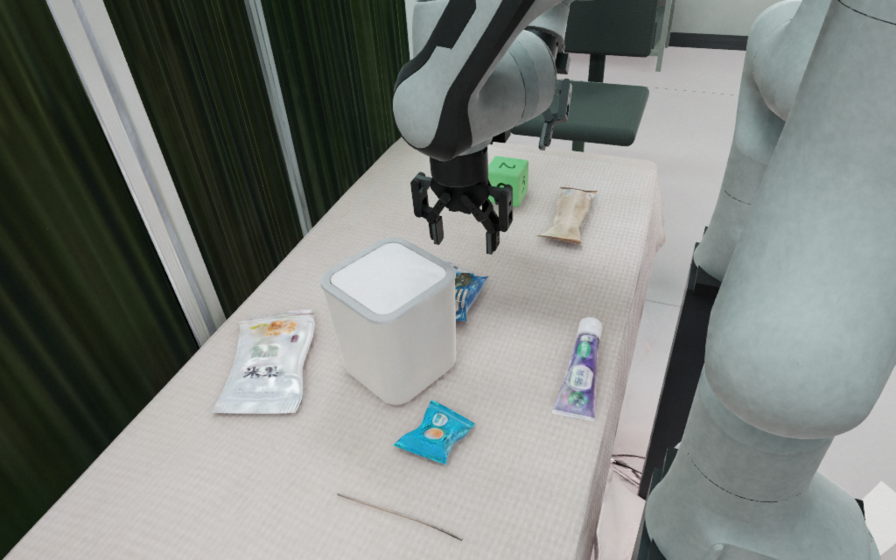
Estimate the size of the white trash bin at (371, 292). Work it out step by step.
True size ≈ 21.4 cm
Edge pixels: (377, 241), (420, 391)
Size in the image = √((420 − 377)² + (391 − 241)²) = 156 px
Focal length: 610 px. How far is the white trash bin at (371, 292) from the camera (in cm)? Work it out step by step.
Distance from the camera = focal length × true size / size in the image = 610 × 21.4 / 156 = 83.7 cm
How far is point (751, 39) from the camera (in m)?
0.838
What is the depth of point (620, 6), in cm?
220.2
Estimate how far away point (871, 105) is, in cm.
31.7
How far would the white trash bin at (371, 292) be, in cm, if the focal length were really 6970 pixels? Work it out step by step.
Distance from the camera = focal length × true size / size in the image = 6970 × 21.4 / 156 = 956.1 cm
